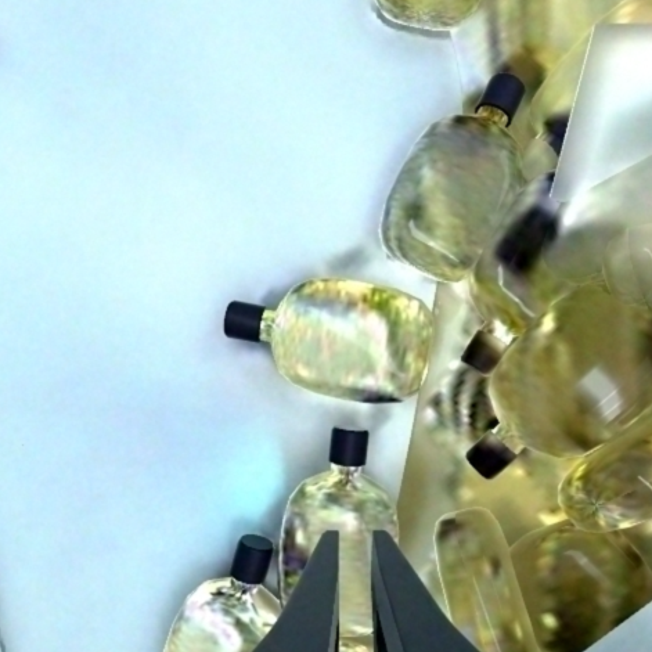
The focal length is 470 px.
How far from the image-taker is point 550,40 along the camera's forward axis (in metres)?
0.197

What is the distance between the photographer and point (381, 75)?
0.205m

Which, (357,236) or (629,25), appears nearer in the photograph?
(629,25)

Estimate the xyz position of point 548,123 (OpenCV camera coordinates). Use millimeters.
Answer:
(83, -73, 178)

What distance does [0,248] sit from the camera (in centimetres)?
20.4

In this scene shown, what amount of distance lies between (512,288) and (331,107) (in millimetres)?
106

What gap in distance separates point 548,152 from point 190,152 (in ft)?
0.463

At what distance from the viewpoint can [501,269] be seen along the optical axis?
0.169m

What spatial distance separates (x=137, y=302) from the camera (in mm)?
201

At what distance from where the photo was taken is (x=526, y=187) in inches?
6.91

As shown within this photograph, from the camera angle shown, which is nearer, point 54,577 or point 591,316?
point 591,316

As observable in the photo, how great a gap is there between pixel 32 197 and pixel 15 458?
109mm

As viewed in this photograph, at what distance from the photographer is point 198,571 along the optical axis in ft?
0.629

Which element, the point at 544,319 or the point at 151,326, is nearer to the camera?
the point at 544,319

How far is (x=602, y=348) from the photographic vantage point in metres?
0.151

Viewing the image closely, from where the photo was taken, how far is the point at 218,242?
0.201 metres

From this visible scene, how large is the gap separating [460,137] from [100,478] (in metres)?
0.197

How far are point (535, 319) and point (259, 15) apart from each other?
166 mm

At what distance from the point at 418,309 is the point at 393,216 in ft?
0.119

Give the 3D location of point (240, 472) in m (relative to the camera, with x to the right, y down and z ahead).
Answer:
(-0.035, 0.062, 0.194)

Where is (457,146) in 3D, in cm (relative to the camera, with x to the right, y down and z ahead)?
(4.9, -6.5, 17.8)
